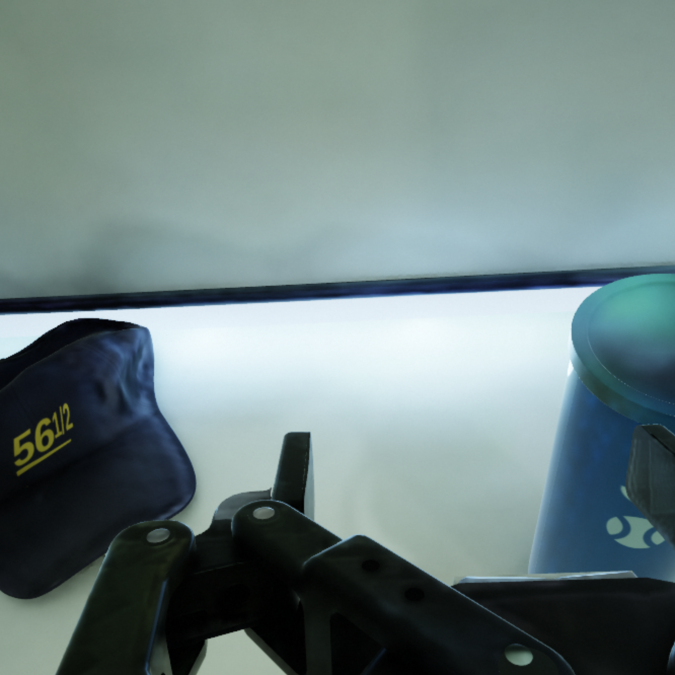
Query: Move the jaws to point at pixel (96, 173): how far each way?
a. right 23 centimetres / down 7 centimetres b. left 23 centimetres / up 7 centimetres c. right 23 centimetres / up 7 centimetres d. left 23 centimetres / down 7 centimetres
Result: b
Query: sideways offset pixel (117, 107) vs gripper
a. right 20 centimetres b. left 20 centimetres
Result: b
Query: Per the end effector's camera, does it need to go up or down to point at pixel (117, 107)?
a. down b. up
Result: b
Query: Tell me the sideways offset of pixel (92, 70) relative to the end effector.
a. right 21 centimetres b. left 21 centimetres
Result: b
Query: Along the line the hand is pointing, how far ahead of the fingertips does pixel (96, 173) lie?
a. 56 centimetres b. 35 centimetres
Result: b
